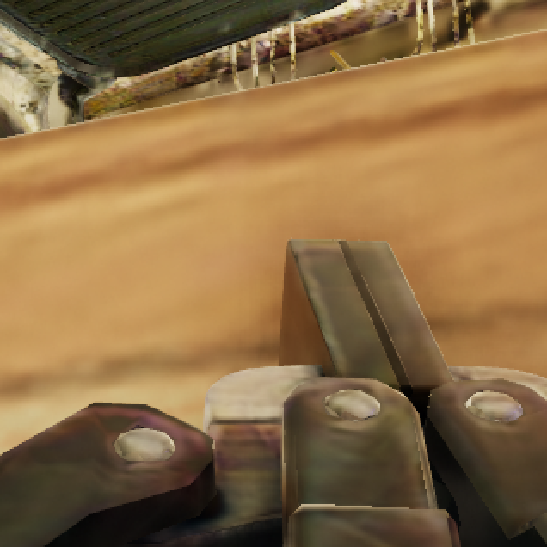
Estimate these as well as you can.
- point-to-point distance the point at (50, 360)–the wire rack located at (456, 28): 84.9 centimetres
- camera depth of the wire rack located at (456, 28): 101.5 centimetres
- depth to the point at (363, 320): 14.7 centimetres
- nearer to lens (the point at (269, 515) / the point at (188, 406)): the point at (269, 515)
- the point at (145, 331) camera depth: 19.6 centimetres
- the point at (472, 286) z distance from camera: 18.4 centimetres
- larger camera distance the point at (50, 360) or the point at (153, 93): the point at (153, 93)
